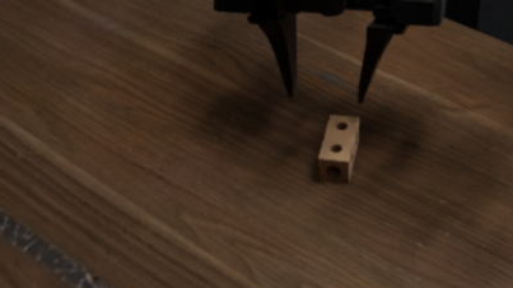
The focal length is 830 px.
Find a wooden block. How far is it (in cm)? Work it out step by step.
Pixel: (336, 165)
Edge pixels: (322, 145), (356, 153)
Apparent span = √((356 - 322)² + (153 - 145)²) = 35 px
True span ≈ 3.2 cm
Depth = focal length · true span / apparent span = 830 · 3.2 / 35 = 75.9 cm
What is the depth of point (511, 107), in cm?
76.8
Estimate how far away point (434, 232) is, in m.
0.668
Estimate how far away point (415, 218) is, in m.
0.679
